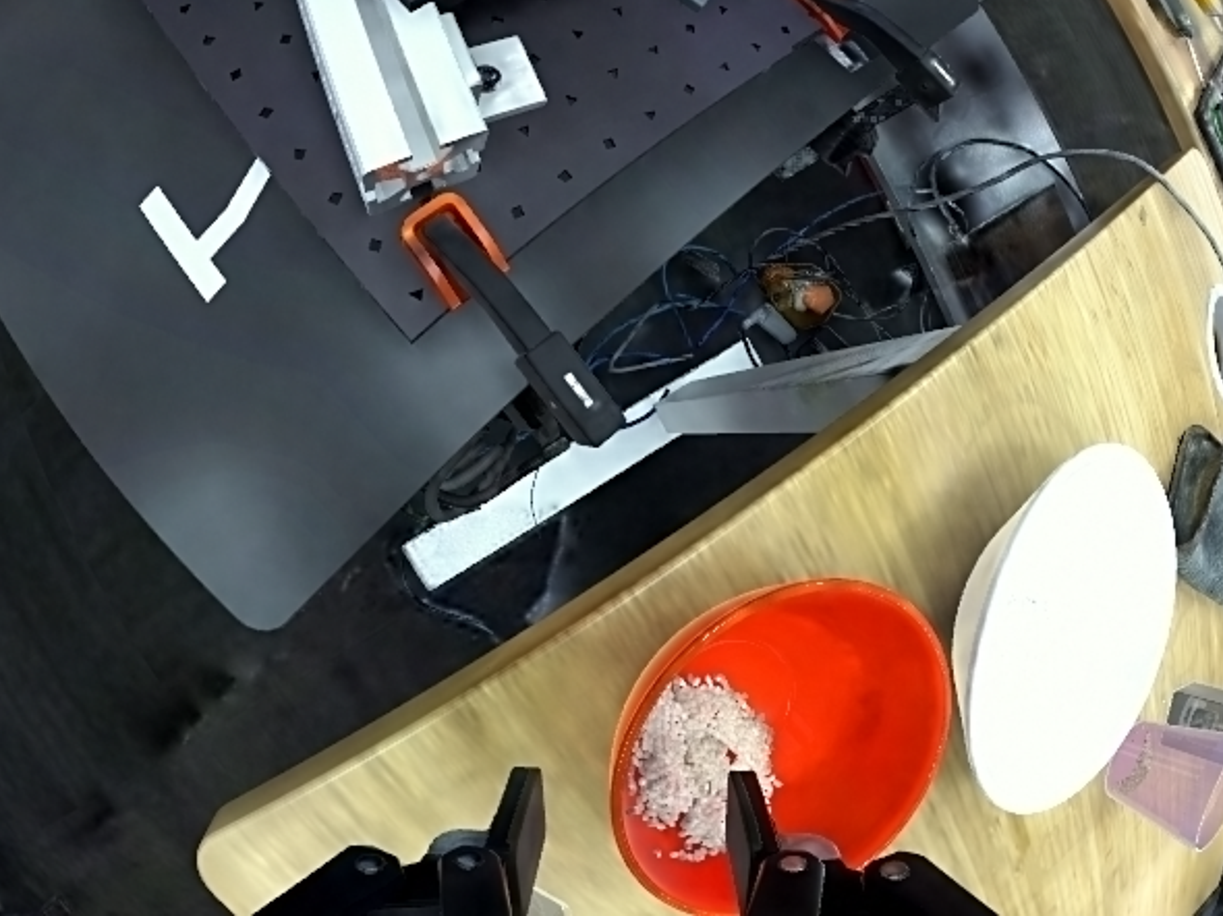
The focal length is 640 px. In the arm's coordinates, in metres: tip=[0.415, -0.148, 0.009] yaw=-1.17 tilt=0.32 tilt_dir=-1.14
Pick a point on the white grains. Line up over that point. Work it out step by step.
White grains: at (755, 747)
Where the gripper would land: (618, 768)
Error right in the picture ≈ 0.054 m
Error up in the picture ≈ -0.014 m (as if seen from straight overhead; perspective puts the point's pixel above the landing spot)
Picture right, in the arm's axes = (cos(yaw), sin(yaw)) = (cos(-1.17), sin(-1.17)) = (0.390, -0.921)
Picture up, in the arm's axes = (-sin(yaw), cos(yaw)) = (0.921, 0.390)
Move = error right · picture right + error up · picture up = 0.054 · (0.390, -0.921) + (-0.014) · (0.921, 0.390) = (0.008, -0.055) m
Goal = tip + move = (0.415, -0.148) + (0.008, -0.055) = (0.423, -0.203) m
Distance to move = √(0.008² + (-0.055)²) = 0.056 m
Lined up before the move (within 0.02 m)? 0.056 ≥ 0.02, so no
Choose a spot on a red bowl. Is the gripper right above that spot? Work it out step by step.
Red bowl: at (865, 763)
Where the gripper would land: (618, 768)
Error right in the picture ≈ 0.088 m
Error up in the picture ≈ -0.021 m
Picture right, in the arm's axes = (cos(yaw), sin(yaw)) = (cos(-1.17), sin(-1.17)) = (0.390, -0.921)
Picture up, in the arm's axes = (-sin(yaw), cos(yaw)) = (0.921, 0.390)
Move = error right · picture right + error up · picture up = 0.088 · (0.390, -0.921) + (-0.021) · (0.921, 0.390) = (0.015, -0.089) m
Goal = tip + move = (0.415, -0.148) + (0.015, -0.089) = (0.430, -0.237) m
Distance to move = √(0.015² + (-0.089)²) = 0.090 m
Lined up (within 0.02 m)? 0.090 ≥ 0.02, so no
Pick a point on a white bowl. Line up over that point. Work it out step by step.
White bowl: at (1110, 649)
Where the gripper would land: (618, 768)
Error right in the picture ≈ 0.250 m
Error up in the picture ≈ -0.016 m (as if seen from straight overhead; perspective puts the point's pixel above the landing spot)
Picture right, in the arm's axes = (cos(yaw), sin(yaw)) = (cos(-1.17), sin(-1.17)) = (0.390, -0.921)
Picture up, in the arm's axes = (-sin(yaw), cos(yaw)) = (0.921, 0.390)
Move = error right · picture right + error up · picture up = 0.250 · (0.390, -0.921) + (-0.016) · (0.921, 0.390) = (0.083, -0.236) m
Goal = tip + move = (0.415, -0.148) + (0.083, -0.236) = (0.498, -0.384) m
Distance to move = √(0.083² + (-0.236)²) = 0.250 m
Lined up before the move (within 0.02 m)? 0.250 ≥ 0.02, so no
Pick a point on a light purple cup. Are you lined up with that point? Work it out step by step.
Light purple cup: at (1139, 778)
Where the gripper would land: (618, 768)
Error right in the picture ≈ 0.320 m
Error up in the picture ≈ -0.117 m
Picture right, in the arm's axes = (cos(yaw), sin(yaw)) = (cos(-1.17), sin(-1.17)) = (0.390, -0.921)
Picture up, in the arm's axes = (-sin(yaw), cos(yaw)) = (0.921, 0.390)
Move = error right · picture right + error up · picture up = 0.320 · (0.390, -0.921) + (-0.117) · (0.921, 0.390) = (0.017, -0.340) m
Goal = tip + move = (0.415, -0.148) + (0.017, -0.340) = (0.432, -0.488) m
Distance to move = √(0.017² + (-0.340)²) = 0.340 m
Lined up (within 0.02 m)? 0.340 ≥ 0.02, so no
